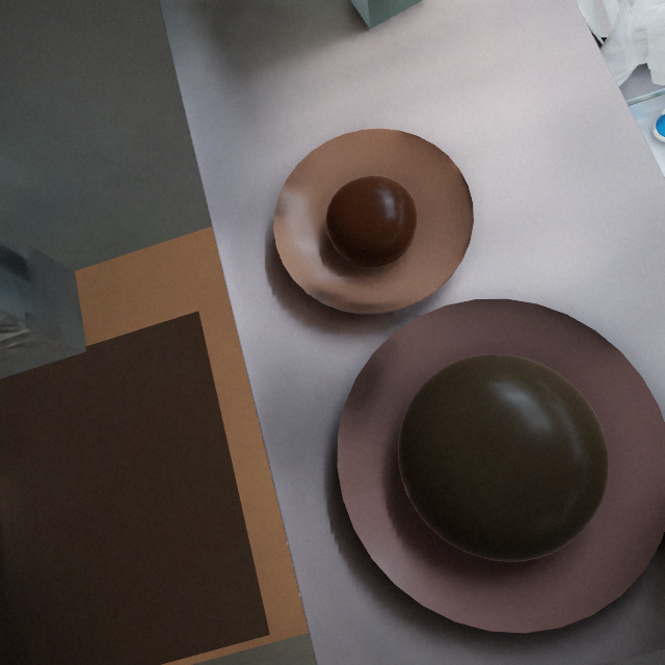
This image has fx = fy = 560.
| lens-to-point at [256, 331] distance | 35 cm |
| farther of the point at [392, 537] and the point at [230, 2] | the point at [230, 2] |
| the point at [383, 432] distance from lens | 31 cm |
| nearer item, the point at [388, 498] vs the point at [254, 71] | the point at [388, 498] |
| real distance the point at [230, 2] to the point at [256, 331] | 25 cm |
